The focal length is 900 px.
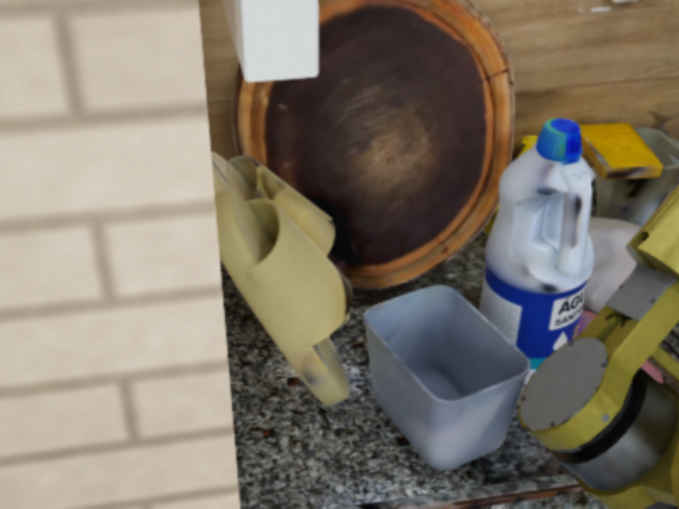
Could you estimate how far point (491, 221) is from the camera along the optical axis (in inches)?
45.66

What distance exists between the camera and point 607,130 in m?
1.188

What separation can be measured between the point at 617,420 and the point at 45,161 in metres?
0.357

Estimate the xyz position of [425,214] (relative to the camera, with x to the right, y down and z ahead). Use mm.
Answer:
(104, -49, 1089)

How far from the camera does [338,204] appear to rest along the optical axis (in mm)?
1061

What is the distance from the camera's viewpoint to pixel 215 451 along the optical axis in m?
0.617

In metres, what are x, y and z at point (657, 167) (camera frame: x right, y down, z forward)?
(0.393, -0.108, 1.118)

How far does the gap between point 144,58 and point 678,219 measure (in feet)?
1.052

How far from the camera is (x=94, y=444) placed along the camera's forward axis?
59.1 centimetres

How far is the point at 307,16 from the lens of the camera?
0.457 m

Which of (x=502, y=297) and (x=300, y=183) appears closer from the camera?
(x=502, y=297)

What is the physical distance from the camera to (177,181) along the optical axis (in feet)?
1.608

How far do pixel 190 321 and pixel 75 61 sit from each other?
17.8 cm

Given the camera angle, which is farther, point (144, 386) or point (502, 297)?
point (502, 297)

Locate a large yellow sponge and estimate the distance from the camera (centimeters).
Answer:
(618,149), 114.7 centimeters

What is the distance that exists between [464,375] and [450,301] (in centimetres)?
8.1

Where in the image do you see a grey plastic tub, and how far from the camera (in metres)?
(426,344), 0.991 metres

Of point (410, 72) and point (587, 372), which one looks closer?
point (587, 372)

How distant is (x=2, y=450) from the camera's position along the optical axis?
0.577 meters
